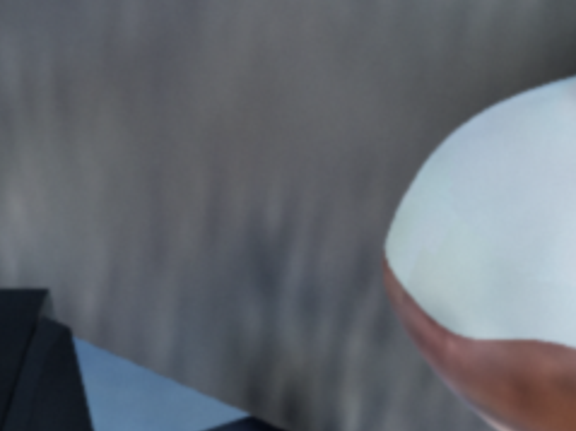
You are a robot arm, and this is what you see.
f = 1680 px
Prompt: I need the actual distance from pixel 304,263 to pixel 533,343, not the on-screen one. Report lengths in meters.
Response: 0.075 meters

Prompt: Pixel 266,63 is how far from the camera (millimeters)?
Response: 199 millimeters

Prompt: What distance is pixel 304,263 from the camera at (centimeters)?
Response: 21.7 centimeters

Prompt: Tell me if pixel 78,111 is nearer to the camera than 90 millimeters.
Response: no

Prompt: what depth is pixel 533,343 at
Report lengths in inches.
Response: 5.7 inches

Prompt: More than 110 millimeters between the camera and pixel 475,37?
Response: yes

